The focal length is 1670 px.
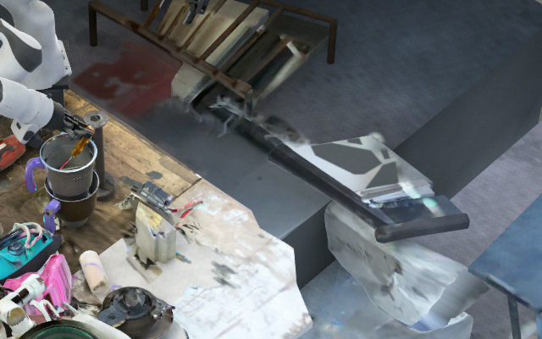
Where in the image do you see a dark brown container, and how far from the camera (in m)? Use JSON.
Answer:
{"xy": [76, 216], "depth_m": 4.398}

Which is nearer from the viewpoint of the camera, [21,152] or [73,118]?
[73,118]

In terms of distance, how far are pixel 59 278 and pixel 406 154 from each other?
6.659ft

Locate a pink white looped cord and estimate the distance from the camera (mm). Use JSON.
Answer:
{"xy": [30, 245], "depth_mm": 4273}

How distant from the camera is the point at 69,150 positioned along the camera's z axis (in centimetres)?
439.5

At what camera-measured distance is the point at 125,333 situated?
4152 mm

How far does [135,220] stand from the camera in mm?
4372

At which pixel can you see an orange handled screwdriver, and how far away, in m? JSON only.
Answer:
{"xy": [83, 141], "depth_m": 4.300}

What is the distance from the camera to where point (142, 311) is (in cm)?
415.9

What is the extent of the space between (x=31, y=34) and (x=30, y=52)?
1.791 feet

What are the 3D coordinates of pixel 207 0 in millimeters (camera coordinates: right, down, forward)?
(-169, -446, 4408)

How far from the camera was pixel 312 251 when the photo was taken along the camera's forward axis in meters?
5.752

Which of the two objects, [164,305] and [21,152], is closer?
[164,305]

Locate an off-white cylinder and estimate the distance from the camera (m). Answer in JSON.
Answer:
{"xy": [97, 275], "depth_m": 4.302}

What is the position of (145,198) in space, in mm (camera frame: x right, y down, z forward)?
(-328, 76, 4349)

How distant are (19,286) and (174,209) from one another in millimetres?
511

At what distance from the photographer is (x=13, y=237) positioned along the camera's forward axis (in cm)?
425.9

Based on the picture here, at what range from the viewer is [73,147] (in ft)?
14.400

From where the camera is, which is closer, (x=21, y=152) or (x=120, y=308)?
(x=120, y=308)

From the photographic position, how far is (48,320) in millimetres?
4103

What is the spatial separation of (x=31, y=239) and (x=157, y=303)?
0.397 m
